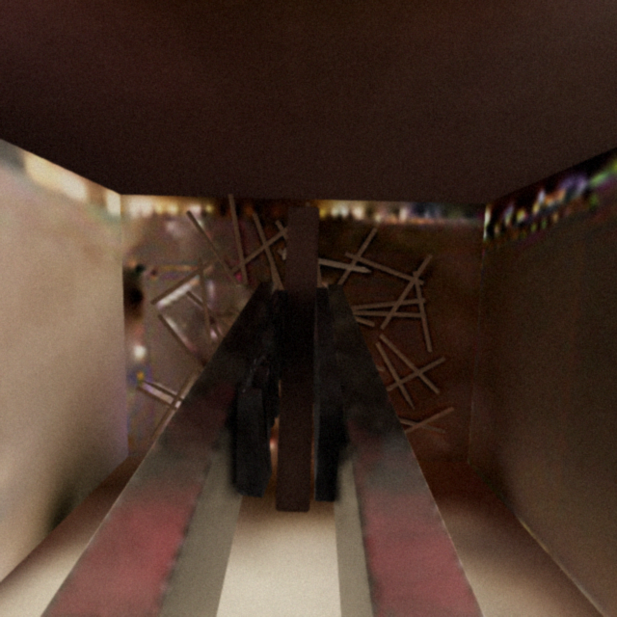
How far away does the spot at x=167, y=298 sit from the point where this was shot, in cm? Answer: around 12.5 cm
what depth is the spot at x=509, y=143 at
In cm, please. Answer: around 7.0 cm
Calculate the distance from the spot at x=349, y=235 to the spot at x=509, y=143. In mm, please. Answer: around 62 mm
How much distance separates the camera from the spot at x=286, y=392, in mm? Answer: around 82 mm
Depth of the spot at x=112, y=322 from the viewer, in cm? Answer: around 11.9 cm
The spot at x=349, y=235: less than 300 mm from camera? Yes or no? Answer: yes
